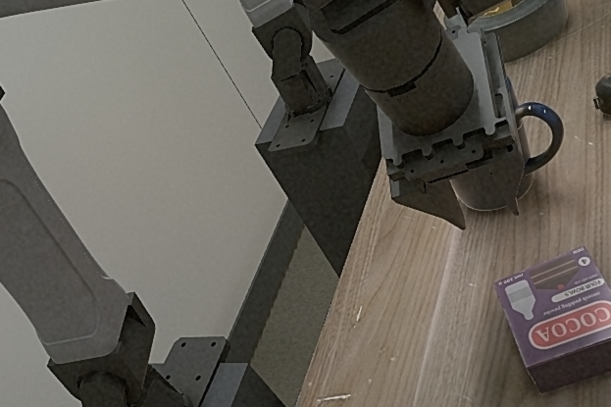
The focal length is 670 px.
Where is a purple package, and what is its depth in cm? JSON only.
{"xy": [549, 327], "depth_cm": 47.7}
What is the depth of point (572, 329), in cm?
46.7
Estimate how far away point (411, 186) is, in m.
0.444
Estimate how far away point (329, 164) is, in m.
0.920
